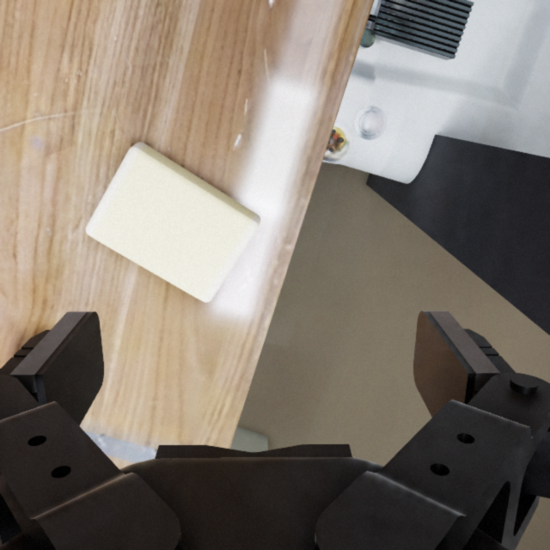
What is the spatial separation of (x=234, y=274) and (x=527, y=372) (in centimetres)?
125.4

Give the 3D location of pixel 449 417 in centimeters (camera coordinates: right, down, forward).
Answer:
(2.7, 2.2, 8.4)

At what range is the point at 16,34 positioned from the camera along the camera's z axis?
1.177 ft

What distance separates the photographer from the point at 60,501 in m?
0.066

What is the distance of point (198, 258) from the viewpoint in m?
0.390

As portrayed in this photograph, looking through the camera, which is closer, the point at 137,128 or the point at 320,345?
the point at 137,128

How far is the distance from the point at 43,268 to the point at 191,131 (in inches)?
6.00

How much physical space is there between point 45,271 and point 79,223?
47 millimetres

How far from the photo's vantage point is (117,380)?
0.439 meters

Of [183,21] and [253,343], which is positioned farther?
[253,343]

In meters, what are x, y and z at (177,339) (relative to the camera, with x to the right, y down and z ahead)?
(-0.077, 0.051, 0.429)

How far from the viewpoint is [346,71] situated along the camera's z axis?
371 mm

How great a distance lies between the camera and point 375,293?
134.8 cm

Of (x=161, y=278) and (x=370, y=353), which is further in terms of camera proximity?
(x=370, y=353)

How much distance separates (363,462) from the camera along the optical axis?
83 millimetres

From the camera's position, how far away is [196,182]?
37.9 centimetres

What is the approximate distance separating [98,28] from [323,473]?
360 millimetres
